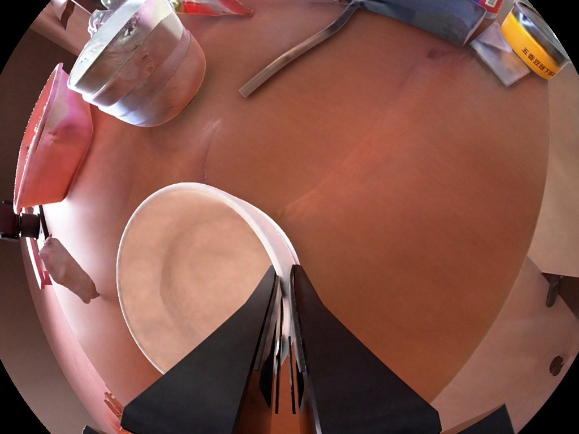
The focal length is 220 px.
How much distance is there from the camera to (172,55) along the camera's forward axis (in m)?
0.13

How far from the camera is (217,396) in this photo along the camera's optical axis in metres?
0.03

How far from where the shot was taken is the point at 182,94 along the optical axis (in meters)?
0.17

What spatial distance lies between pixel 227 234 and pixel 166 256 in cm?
5.2

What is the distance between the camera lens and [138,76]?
0.385ft

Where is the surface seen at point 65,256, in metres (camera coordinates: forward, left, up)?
(0.150, 0.243, -0.043)

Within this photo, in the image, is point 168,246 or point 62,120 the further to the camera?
point 62,120

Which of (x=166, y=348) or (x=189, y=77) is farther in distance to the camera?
(x=189, y=77)

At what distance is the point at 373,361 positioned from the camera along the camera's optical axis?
3.6 centimetres

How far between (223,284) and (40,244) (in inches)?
23.18

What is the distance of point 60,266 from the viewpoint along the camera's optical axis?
0.14 meters

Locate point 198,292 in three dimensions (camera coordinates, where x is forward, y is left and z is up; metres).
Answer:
(0.142, 0.064, -0.053)

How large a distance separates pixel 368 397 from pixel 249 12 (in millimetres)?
344

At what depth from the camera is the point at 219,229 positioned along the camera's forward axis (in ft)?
0.46

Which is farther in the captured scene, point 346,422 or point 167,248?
point 167,248

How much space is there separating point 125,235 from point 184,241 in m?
0.04

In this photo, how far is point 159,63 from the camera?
0.12m
